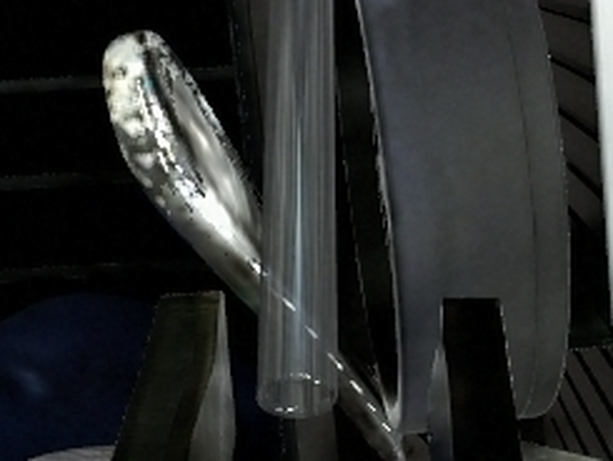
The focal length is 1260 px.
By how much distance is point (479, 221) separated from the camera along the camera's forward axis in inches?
6.08

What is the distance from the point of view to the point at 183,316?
139mm

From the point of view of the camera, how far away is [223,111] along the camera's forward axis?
1.162 ft

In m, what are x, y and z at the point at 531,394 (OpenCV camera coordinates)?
(0.031, 0.023, 0.172)

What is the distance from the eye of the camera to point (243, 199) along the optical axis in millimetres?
156

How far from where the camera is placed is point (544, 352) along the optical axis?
16.4 centimetres

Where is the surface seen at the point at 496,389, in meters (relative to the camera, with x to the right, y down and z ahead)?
(0.019, 0.016, 0.126)

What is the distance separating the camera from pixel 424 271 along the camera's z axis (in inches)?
6.13

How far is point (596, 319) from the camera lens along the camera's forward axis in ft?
0.739

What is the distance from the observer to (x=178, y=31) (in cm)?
35.0

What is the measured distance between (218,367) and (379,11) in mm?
52

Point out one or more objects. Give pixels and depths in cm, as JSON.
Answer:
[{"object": "silver metal utensil", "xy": [223, 224], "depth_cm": 14.9}, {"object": "clear straw", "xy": [298, 331], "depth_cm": 14.4}]
